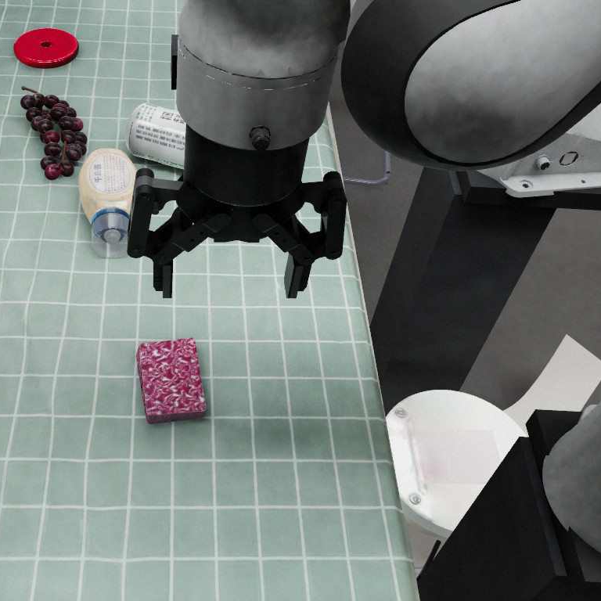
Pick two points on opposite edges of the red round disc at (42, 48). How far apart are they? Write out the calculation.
Real span: about 9.6 cm
Edge pixels: (13, 48), (79, 48)
Apparent span = 79 - 13 = 66 px
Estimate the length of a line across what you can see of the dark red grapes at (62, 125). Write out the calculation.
Real span: about 5.7 cm
Edge pixels: (39, 133), (81, 119)
Apparent span = sqrt((81 - 39)^2 + (133 - 119)^2) = 44 px
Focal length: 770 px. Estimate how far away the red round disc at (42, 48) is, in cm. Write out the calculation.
Distance = focal length * real span / apparent span = 770 * 9.6 / 66 = 112.0 cm
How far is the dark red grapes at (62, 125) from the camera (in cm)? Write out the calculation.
Distance = focal length * real span / apparent span = 770 * 5.7 / 44 = 99.8 cm
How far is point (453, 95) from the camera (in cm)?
29.0
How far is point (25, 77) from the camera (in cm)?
112.1
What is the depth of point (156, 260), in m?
0.532
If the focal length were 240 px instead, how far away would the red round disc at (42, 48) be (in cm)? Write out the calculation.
Distance = focal length * real span / apparent span = 240 * 9.6 / 66 = 34.9 cm
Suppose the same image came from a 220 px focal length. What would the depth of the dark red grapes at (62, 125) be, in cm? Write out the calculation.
Distance = focal length * real span / apparent span = 220 * 5.7 / 44 = 28.5 cm
